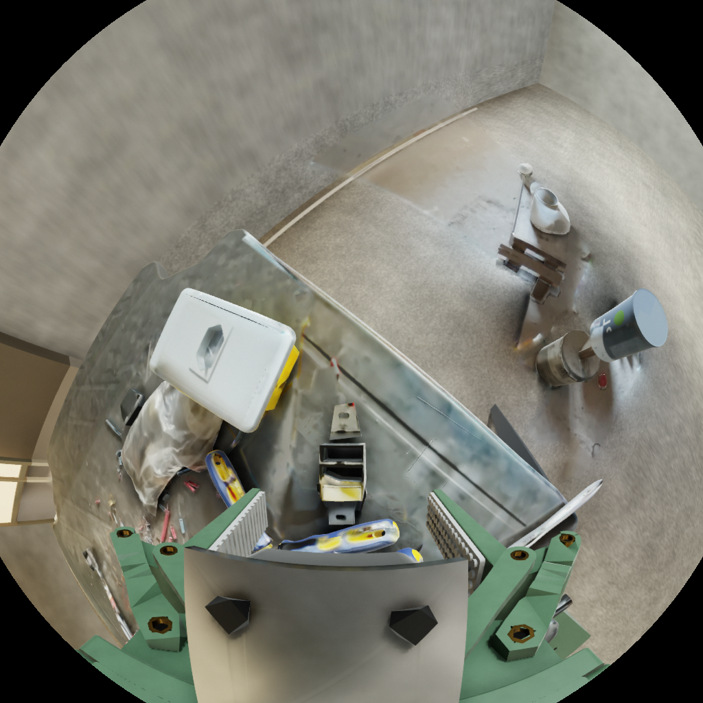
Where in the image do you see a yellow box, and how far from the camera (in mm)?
[252,377], 174 mm

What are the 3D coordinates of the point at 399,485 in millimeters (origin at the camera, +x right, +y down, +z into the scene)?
(36, 100, 192)

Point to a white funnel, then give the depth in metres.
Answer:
[551, 217], 0.905 metres

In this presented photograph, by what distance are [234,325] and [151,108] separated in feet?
2.78

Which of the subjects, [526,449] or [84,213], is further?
[84,213]

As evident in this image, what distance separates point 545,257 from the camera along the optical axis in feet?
2.86

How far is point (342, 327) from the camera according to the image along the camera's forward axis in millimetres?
232

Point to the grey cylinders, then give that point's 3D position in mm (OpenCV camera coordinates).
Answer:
[649, 318], at (645, -71, 358)

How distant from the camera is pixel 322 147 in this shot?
0.97m

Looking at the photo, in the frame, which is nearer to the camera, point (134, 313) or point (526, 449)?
point (134, 313)

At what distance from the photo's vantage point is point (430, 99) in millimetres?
1040

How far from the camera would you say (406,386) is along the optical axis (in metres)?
0.21

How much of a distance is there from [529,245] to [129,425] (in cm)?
125.7

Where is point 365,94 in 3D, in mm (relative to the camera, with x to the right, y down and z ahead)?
(60, -1098, 841)

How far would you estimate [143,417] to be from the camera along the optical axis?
221mm

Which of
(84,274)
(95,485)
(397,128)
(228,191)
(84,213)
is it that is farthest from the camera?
(397,128)

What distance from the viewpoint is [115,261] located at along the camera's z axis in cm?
69.6

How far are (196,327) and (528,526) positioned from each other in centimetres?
30.9

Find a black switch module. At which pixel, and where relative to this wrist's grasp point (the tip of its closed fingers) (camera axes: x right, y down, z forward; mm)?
(346, 496), offset (-1, 14, 32)

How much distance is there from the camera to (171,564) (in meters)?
0.05

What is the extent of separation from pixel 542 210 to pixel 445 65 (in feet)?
3.14
